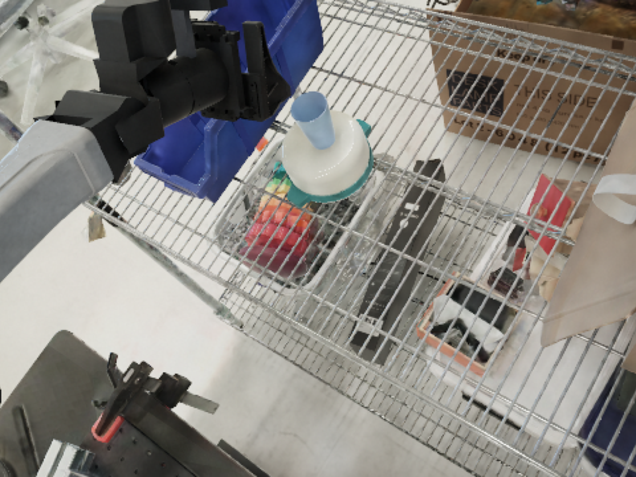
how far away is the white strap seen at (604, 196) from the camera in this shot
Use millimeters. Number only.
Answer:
624
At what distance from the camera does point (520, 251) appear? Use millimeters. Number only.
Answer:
1126
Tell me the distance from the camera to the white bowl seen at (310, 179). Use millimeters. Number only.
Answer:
831
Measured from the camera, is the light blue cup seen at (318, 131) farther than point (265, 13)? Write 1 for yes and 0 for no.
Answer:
0
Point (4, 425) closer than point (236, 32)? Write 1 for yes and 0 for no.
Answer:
0
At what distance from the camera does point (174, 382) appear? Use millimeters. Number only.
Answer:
816
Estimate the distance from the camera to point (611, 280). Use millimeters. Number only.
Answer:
590
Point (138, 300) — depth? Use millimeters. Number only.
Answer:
1756
